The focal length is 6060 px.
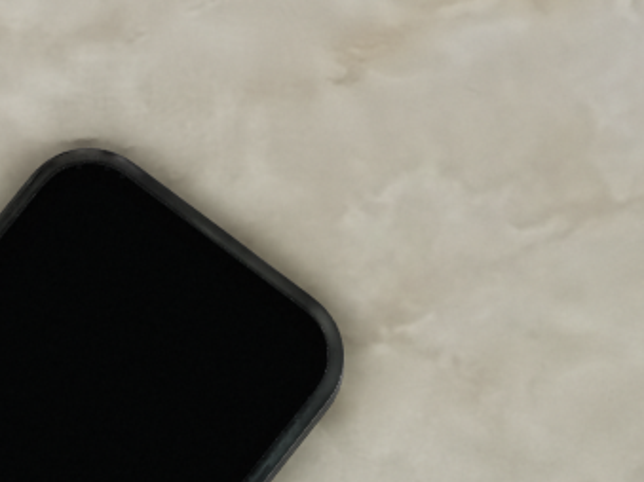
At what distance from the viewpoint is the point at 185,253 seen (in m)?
1.219

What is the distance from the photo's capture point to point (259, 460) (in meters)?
1.208

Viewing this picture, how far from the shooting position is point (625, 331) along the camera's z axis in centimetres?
122.6

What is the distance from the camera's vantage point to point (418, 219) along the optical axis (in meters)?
1.233

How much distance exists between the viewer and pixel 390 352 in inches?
48.24

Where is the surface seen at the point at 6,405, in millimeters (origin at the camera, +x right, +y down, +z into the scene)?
(-63, 33, 1211)

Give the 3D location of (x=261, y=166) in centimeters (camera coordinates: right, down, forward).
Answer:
(-1.2, -1.5, 123.6)

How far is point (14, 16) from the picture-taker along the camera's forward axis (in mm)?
1245

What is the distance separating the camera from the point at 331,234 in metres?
1.232

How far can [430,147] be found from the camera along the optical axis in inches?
48.68

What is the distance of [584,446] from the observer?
1.220m

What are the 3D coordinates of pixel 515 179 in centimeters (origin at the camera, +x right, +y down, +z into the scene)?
(3.9, -1.3, 123.5)
